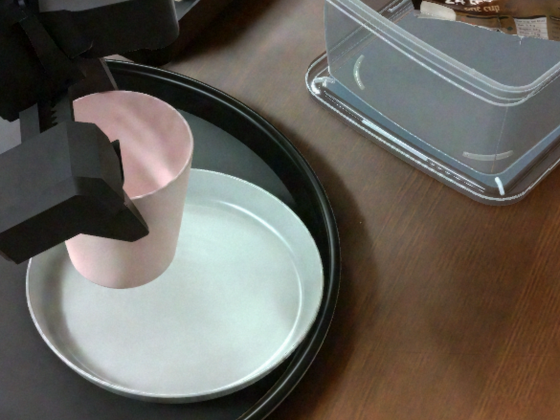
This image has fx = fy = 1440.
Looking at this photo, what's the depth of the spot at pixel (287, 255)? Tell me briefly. Depth: 93.5 centimeters.
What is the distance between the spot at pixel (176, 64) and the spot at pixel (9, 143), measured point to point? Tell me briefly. approx 14.4 centimeters
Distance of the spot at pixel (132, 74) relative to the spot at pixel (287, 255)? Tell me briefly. Looks like 19.2 centimeters.
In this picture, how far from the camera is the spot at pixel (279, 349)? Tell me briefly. Estimated at 88.4 centimeters.
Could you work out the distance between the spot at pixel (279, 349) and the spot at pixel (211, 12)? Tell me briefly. 31.5 centimeters or so.
